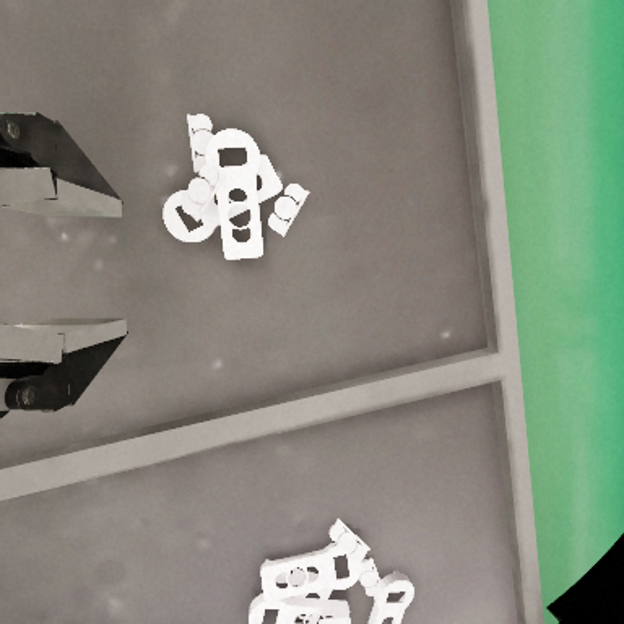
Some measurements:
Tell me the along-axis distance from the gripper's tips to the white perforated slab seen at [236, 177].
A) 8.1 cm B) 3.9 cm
B

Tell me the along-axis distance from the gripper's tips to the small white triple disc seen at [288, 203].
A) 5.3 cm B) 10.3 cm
A

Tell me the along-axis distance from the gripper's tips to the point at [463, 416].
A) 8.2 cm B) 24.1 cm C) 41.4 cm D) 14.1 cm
A

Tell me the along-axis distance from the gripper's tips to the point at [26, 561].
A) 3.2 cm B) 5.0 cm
B

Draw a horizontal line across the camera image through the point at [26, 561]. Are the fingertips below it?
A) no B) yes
A

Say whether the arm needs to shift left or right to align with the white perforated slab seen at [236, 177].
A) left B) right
B

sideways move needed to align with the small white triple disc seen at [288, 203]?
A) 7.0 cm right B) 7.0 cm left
A

